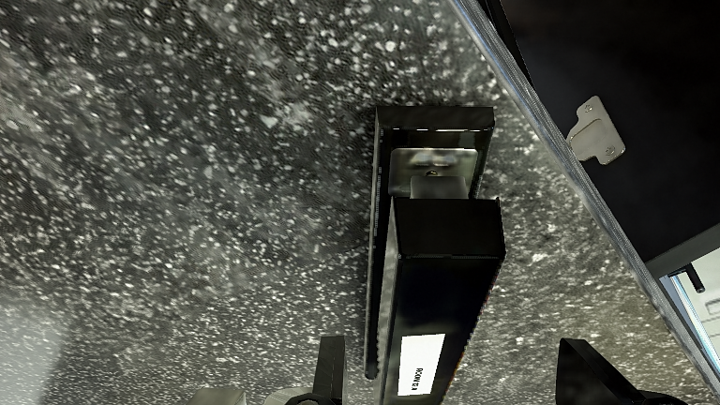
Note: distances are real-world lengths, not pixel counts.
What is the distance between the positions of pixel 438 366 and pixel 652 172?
0.204m

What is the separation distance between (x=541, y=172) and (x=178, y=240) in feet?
0.464

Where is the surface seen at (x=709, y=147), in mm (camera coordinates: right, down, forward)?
(189, -30, 287)

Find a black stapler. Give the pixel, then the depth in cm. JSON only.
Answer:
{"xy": [439, 261], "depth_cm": 13.1}

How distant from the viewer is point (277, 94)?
0.163m

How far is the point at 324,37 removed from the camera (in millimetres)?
149

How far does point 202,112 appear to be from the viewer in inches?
6.59

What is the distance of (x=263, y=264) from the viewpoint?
0.225 metres

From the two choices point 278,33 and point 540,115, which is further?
point 540,115

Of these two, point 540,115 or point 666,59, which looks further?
point 666,59

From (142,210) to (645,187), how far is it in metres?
0.271

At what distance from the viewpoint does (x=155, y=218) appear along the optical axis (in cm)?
20.4

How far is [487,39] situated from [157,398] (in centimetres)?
28.4

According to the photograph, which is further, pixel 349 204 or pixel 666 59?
pixel 666 59

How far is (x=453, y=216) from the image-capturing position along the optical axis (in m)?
0.139

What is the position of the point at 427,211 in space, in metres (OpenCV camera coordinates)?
(0.018, 0.002, 0.139)

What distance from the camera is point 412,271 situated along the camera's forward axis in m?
0.135

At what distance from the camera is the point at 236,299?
0.799ft
